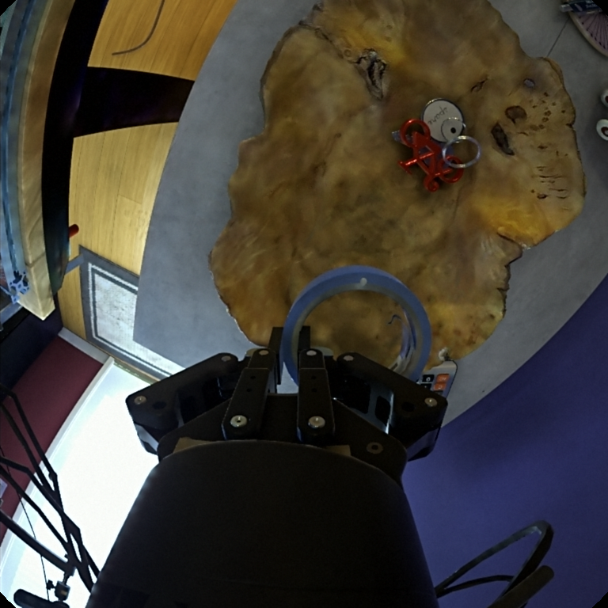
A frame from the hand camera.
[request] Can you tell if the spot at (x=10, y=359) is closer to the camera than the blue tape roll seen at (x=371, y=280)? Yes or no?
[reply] No.
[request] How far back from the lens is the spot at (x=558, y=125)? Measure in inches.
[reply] 4.2 inches.
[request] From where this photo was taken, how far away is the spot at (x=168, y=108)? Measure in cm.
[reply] 42.6 centimeters.
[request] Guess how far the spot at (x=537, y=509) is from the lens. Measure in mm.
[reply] 185 millimeters.
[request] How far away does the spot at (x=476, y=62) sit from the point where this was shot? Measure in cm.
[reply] 10.9 centimeters.
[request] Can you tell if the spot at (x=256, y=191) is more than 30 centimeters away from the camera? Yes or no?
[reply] No.
